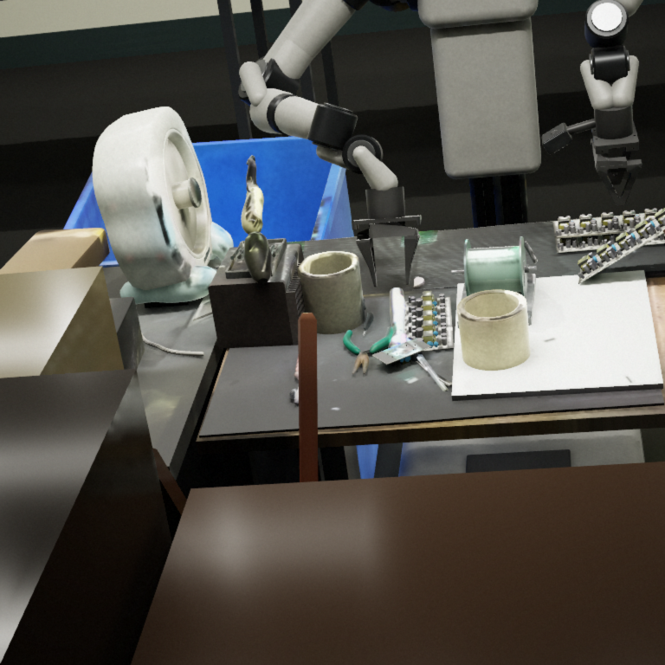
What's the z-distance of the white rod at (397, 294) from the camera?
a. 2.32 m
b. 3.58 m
a
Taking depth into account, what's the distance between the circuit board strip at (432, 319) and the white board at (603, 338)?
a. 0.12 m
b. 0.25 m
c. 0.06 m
b
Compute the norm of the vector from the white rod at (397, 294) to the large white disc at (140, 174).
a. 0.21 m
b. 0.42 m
b
